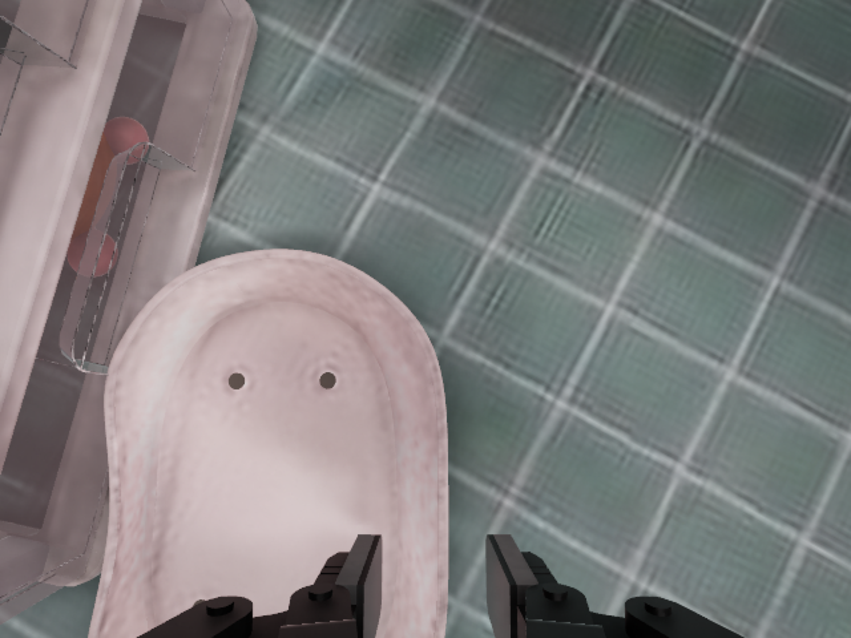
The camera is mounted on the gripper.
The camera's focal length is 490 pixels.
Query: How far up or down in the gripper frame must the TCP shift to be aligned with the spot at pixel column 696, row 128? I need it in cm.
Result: 14.8 centimetres up
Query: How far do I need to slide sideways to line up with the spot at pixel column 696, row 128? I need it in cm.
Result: 9.9 centimetres right
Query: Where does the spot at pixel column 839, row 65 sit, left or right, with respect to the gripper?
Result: right
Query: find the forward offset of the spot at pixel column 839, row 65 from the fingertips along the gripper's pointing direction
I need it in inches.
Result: approx. 1.3 inches
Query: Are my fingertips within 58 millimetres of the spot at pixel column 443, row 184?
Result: nope
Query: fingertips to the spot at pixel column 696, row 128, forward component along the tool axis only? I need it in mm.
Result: approx. 32 millimetres
